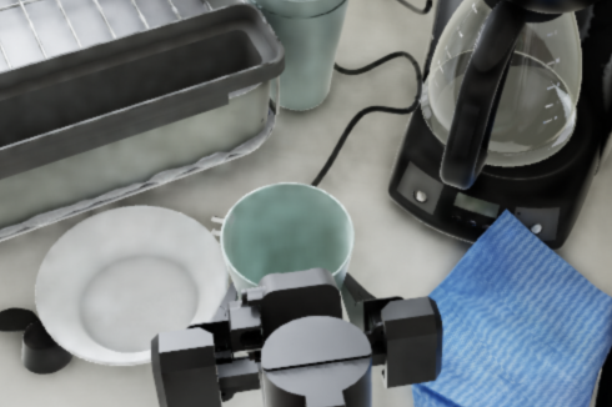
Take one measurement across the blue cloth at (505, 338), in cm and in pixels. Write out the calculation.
Physical span ≈ 14.7 cm
Edges: (431, 292), (593, 392)
Span in pixels = sqrt((593 - 431)^2 + (392 - 292)^2) = 190 px
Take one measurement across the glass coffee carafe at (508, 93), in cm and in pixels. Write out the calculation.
Physical span ≈ 13.8 cm
Edges: (429, 67), (576, 116)
Span in pixels = sqrt((576 - 429)^2 + (116 - 67)^2) = 155 px
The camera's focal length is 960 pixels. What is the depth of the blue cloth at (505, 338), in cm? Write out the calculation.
Depth = focal length * physical span / span in pixels = 960 * 14.7 / 190 = 74.3 cm
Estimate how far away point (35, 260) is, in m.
0.757
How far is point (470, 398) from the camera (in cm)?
70.5
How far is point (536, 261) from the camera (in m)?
0.783
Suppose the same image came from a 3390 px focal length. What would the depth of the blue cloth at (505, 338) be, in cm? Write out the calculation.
Depth = focal length * physical span / span in pixels = 3390 * 14.7 / 190 = 262.3 cm
